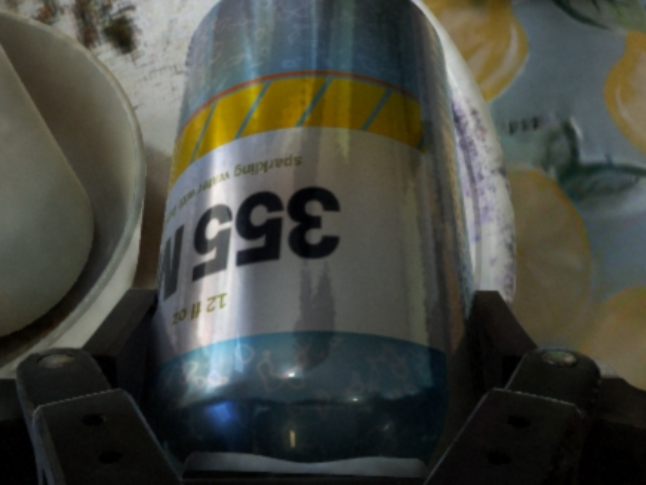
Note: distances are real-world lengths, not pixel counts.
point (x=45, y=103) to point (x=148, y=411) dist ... 20.0 cm
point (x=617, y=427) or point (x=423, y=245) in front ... Point (x=617, y=427)
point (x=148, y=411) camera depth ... 13.2 cm
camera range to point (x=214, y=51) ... 17.0 cm
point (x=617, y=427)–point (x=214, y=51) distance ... 11.2 cm
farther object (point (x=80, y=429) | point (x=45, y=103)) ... Point (x=45, y=103)
